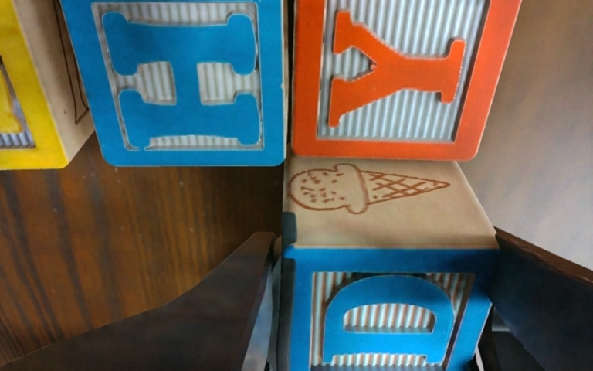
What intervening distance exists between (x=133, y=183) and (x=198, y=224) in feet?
0.063

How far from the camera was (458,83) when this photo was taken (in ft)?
0.221

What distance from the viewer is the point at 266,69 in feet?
0.217

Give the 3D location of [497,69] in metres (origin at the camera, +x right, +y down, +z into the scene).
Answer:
(0.029, -0.016, 0.066)

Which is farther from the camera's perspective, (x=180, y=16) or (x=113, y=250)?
(x=113, y=250)

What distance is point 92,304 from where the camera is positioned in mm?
138

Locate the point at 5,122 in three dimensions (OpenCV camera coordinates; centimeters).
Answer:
(-4.4, -1.0, 7.0)

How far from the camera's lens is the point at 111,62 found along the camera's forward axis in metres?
0.065

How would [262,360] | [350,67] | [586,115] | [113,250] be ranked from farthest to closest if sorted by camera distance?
[113,250]
[586,115]
[350,67]
[262,360]

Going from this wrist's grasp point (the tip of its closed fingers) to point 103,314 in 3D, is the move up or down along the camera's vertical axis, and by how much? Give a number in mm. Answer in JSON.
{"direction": "down", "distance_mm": 25}

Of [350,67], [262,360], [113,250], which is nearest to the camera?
[262,360]

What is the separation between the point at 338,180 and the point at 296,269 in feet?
0.057

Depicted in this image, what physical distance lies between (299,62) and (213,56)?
0.48 inches

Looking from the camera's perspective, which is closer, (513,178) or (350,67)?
(350,67)

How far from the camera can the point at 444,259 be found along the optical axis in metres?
0.061

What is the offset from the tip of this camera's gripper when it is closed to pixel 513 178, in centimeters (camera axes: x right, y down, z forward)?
(4.1, -1.6, 3.2)

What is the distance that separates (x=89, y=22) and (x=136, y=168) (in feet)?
0.174

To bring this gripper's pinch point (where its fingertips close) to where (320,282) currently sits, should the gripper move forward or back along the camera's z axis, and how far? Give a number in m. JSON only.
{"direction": "back", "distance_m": 0.017}

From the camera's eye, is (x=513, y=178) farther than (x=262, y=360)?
Yes

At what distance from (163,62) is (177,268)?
0.076m

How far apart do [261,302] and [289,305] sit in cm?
2.2

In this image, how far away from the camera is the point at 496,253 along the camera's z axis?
60mm

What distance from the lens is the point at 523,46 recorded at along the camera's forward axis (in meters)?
0.095

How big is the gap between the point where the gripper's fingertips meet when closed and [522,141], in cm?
5.4

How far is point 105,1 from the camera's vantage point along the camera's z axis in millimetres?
61

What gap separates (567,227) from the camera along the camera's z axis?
0.399ft

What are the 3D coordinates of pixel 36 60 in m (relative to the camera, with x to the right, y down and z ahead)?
(-0.037, -0.018, 0.066)
